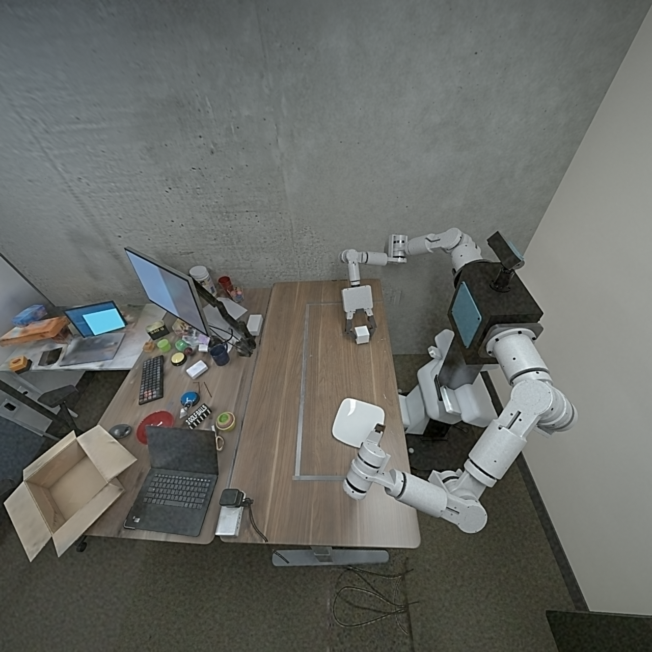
How far does the white power strip at (x=233, y=522) lie from the point of view of this shot? I need it in m. Return JSON. -> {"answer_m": 1.07}
depth of the black laptop at (x=172, y=503)
I need it in m. Return JSON. -> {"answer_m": 1.20}
The black keyboard at (x=151, y=389) vs pixel (x=362, y=36): is the first one farther from the camera? Return JSON. -> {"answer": true}
